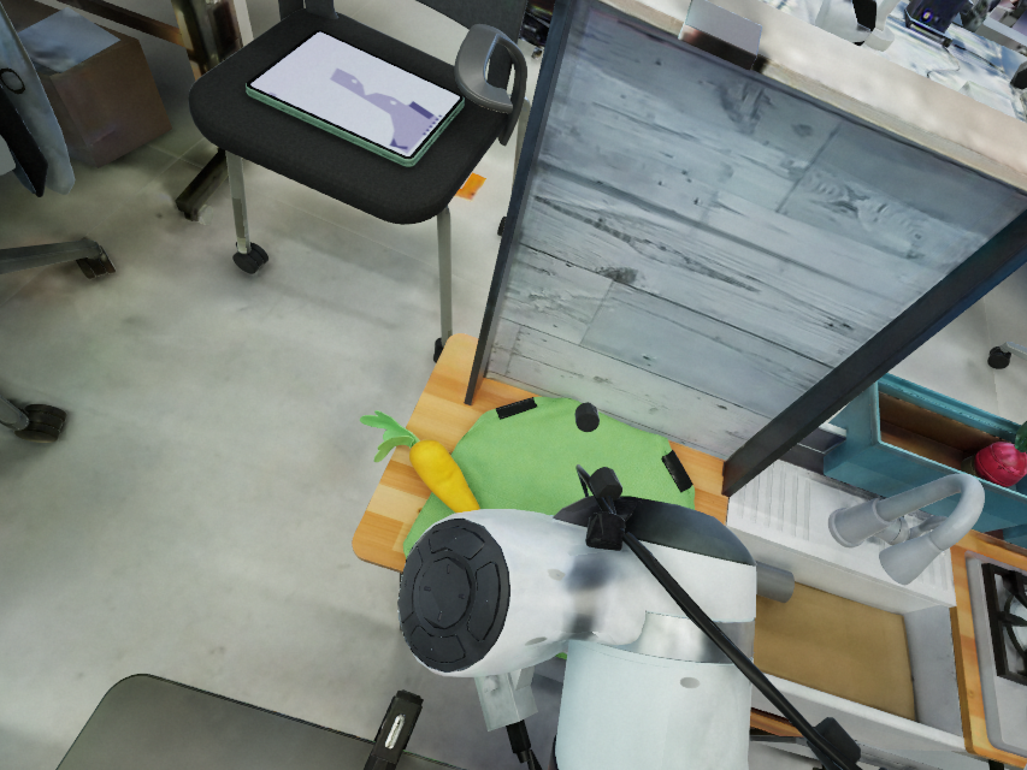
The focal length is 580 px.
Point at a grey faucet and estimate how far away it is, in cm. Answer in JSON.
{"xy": [905, 568], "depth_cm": 56.5}
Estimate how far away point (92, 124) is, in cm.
129.3
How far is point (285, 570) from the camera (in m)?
1.056
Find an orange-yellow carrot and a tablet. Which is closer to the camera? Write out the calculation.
Orange-yellow carrot: at (443, 471), depth ≈ 60.3 cm
Tablet: at (388, 95), depth ≈ 103.2 cm
Comparison: 60.3 < 103.2
Closer to the camera: orange-yellow carrot
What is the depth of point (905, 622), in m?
0.805
